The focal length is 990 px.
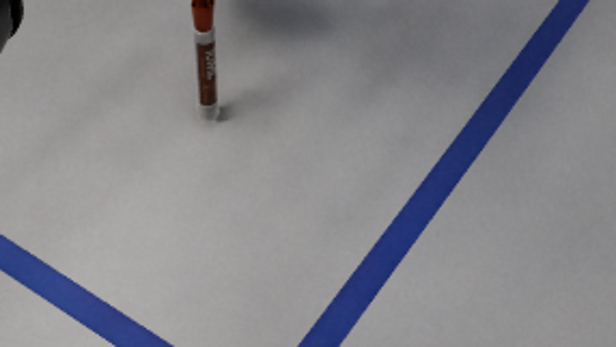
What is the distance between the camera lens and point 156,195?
2.493 ft

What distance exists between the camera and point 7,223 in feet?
2.403

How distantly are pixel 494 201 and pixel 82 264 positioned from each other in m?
0.319

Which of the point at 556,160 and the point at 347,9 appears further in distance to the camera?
the point at 347,9

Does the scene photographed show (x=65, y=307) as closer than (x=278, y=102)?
Yes

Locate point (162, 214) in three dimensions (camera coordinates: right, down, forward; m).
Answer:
(-0.111, 0.031, 0.748)

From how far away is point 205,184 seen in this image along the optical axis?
0.770 metres

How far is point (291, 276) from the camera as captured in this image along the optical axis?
0.721 m

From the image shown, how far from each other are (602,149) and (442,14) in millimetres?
198

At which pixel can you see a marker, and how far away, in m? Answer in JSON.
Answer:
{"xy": [207, 102], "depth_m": 0.795}

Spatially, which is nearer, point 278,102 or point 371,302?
point 371,302

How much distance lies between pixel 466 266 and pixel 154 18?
0.363 meters

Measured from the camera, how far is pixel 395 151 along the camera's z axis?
2.644 ft

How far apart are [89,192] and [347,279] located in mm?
210

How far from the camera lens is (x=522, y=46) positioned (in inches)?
35.35

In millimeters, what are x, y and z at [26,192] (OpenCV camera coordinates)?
(-216, 15, 752)

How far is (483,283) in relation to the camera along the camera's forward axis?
28.73 inches

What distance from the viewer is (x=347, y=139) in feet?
2.661
